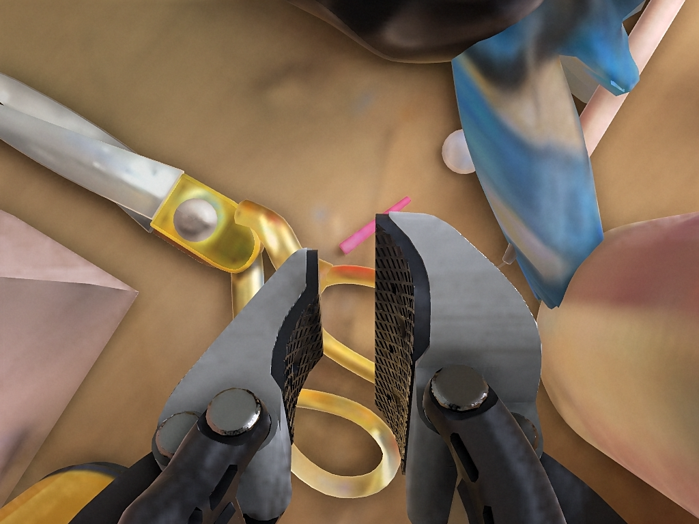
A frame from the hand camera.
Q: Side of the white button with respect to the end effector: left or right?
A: right
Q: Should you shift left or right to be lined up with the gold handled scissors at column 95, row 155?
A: Confirmed: left.
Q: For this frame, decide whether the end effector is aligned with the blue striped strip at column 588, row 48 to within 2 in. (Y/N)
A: N
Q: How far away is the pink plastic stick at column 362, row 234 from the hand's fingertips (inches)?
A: 2.0 in in a straight line.
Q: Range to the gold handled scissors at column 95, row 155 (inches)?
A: Somewhere near 7.1 in.
